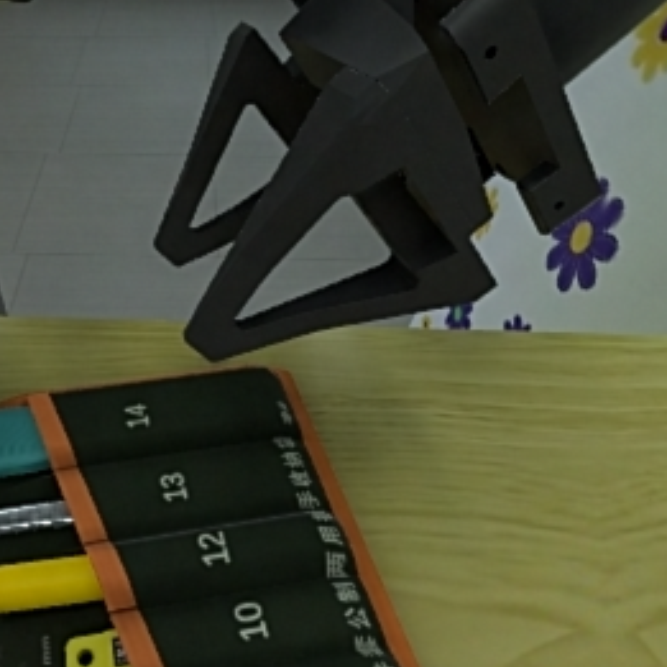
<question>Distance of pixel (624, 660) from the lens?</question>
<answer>23.9 cm</answer>
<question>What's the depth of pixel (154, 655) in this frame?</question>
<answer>16.9 cm</answer>
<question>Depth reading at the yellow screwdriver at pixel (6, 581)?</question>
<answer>16.5 cm</answer>
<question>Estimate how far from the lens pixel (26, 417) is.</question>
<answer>21.9 cm</answer>
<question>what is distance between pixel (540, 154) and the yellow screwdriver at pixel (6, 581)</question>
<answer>20.8 cm</answer>
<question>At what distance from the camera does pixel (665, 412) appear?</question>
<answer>34.7 cm</answer>
